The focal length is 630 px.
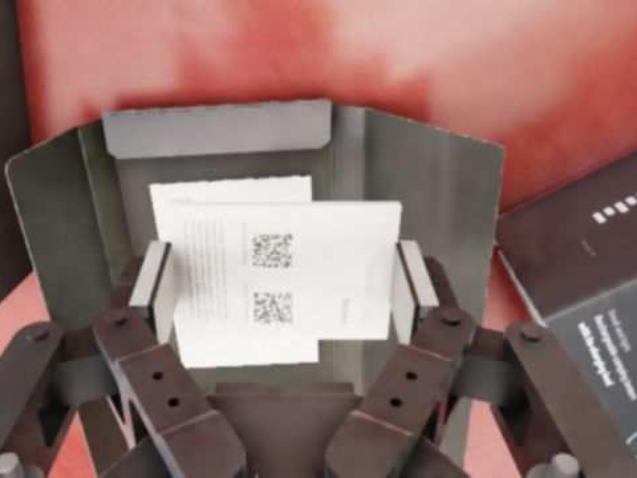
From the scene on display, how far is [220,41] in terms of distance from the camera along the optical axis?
245 millimetres

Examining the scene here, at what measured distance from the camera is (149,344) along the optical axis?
0.148m

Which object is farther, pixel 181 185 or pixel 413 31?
pixel 181 185

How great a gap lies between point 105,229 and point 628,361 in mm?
217

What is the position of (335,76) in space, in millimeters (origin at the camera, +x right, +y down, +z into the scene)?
(7, -66, 255)

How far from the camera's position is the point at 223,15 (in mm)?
240

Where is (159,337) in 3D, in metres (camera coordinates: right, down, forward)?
(-0.044, 0.027, 0.172)

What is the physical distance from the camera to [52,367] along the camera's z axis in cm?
14.3

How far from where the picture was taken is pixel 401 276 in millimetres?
185

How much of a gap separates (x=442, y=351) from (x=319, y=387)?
0.031 meters

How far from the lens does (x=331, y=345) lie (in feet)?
1.058

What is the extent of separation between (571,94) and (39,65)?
0.712 ft

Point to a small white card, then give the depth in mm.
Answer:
(271, 250), 195 mm

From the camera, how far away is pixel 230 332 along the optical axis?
210 mm

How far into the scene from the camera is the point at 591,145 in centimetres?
27.7

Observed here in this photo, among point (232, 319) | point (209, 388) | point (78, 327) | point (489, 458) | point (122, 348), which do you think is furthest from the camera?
point (489, 458)

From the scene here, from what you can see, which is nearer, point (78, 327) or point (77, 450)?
point (78, 327)

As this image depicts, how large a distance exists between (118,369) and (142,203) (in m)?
0.151
